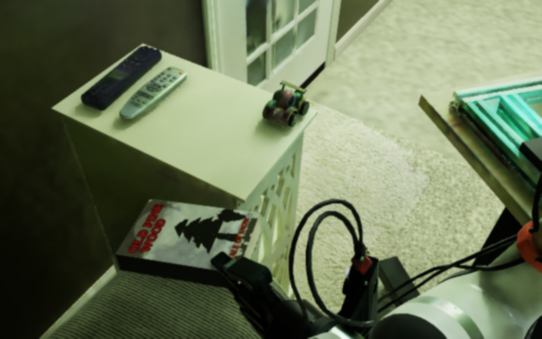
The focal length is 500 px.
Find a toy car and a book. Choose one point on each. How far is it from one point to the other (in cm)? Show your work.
Toy car: at (285, 108), depth ≈ 89.2 cm
Book: at (182, 239), depth ≈ 67.2 cm
Gap in the image plane ≈ 24.9 cm
Depth gap = 89.2 - 67.2 = 22.0 cm
Total distance = √(gap in the image plane² + depth gap²) = √(24.9² + 22.0²) = 33.2 cm
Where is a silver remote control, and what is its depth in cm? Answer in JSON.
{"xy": [152, 97], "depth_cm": 92.0}
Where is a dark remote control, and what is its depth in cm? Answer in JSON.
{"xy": [118, 79], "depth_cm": 95.9}
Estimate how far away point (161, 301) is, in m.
0.731
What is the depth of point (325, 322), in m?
0.529
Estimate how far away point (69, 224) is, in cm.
124.5
